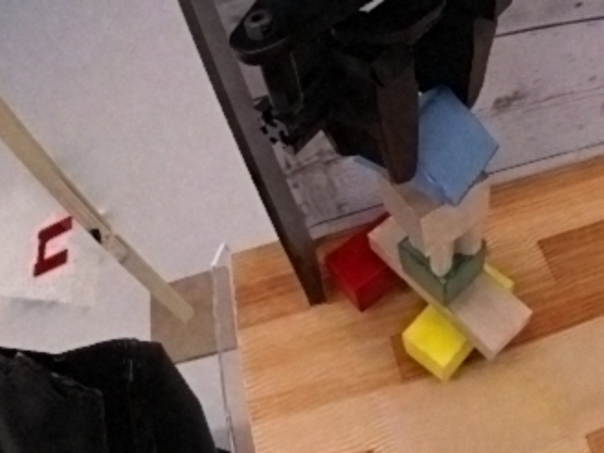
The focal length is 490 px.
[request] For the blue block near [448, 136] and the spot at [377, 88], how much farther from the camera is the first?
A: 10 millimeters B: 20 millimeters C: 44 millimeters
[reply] C
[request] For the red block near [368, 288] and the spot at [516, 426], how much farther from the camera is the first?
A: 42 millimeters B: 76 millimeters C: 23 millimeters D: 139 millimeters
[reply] A
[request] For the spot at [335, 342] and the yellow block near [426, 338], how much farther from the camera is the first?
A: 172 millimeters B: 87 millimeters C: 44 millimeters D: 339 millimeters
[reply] C
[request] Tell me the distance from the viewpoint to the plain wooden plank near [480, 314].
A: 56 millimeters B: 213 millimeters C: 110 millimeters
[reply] B
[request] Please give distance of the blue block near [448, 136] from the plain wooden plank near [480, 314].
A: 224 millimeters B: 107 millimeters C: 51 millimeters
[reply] B
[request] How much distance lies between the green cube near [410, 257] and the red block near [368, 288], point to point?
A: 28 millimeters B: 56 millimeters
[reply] B
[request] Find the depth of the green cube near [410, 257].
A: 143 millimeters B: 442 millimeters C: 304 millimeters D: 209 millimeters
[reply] D
